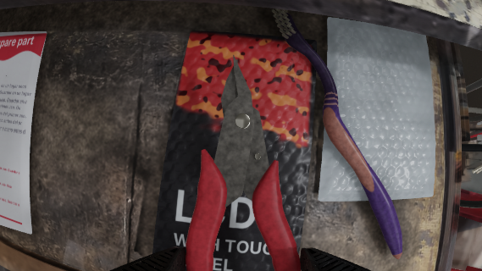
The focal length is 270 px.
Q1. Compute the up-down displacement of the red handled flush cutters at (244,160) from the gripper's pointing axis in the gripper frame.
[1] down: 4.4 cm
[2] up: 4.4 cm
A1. 2

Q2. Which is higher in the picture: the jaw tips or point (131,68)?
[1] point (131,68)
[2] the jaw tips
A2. 1

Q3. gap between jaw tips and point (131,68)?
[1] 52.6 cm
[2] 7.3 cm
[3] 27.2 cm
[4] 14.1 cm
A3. 4

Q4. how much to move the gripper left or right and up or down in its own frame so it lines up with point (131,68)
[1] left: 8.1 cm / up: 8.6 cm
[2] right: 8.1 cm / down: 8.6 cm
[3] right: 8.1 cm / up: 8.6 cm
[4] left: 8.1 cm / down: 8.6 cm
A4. 1

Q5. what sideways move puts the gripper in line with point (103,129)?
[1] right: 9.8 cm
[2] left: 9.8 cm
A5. 2

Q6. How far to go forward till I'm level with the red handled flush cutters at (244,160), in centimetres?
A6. 0.9 cm

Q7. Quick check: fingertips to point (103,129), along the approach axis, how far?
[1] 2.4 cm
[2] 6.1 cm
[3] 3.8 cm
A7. 2

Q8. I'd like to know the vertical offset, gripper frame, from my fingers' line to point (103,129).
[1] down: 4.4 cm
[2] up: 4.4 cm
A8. 2

